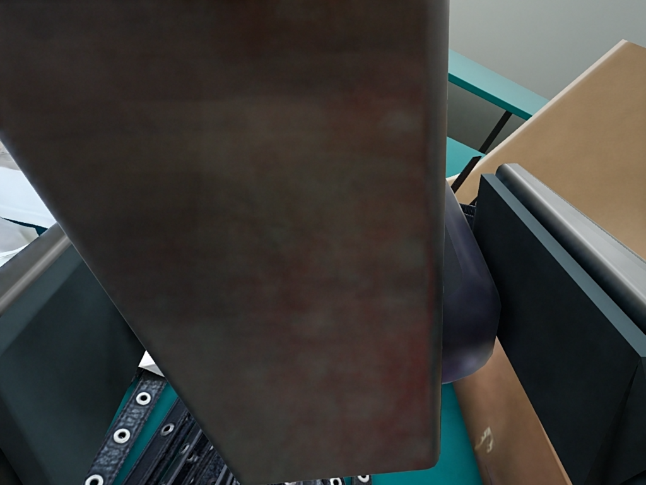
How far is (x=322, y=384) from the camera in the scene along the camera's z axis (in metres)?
0.036

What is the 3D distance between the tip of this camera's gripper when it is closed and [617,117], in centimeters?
53.2

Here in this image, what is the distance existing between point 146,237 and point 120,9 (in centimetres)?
1.2

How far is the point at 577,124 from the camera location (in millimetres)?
526

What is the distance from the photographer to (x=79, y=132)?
0.022 metres

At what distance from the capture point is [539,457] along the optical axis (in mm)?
339

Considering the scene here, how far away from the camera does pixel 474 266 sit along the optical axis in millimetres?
62

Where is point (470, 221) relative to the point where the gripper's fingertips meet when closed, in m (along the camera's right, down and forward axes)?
(0.169, -0.022, 0.425)

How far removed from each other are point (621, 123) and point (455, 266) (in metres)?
0.525

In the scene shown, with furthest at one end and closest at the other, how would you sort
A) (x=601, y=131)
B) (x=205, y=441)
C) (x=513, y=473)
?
(x=601, y=131) > (x=513, y=473) > (x=205, y=441)

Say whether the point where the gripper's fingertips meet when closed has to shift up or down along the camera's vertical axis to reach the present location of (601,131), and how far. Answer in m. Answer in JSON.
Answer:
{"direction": "up", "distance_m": 0.121}

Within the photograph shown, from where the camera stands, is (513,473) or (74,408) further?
(513,473)

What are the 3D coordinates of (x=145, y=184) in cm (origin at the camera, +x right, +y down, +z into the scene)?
(-0.9, -0.3, 2.4)

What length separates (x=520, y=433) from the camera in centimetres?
36.5

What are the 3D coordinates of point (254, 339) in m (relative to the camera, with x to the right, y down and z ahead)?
(-0.005, 0.007, 0.032)

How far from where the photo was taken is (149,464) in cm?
28.7

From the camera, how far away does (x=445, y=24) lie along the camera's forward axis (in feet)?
0.064

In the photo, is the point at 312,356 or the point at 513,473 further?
the point at 513,473

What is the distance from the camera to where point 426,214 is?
25 mm

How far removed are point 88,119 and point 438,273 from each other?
0.022m

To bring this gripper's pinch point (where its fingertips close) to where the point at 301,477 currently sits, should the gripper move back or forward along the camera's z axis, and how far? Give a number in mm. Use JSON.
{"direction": "back", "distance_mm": 31}

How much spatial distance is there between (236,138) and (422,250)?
13mm

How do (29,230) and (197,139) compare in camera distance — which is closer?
(197,139)

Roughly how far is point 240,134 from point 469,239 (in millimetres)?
54

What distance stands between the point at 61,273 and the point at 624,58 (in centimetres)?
65.9

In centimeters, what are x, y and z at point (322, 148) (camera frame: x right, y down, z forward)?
(0.0, -0.5, 2.2)

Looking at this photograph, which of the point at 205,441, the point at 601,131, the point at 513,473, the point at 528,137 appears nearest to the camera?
the point at 205,441
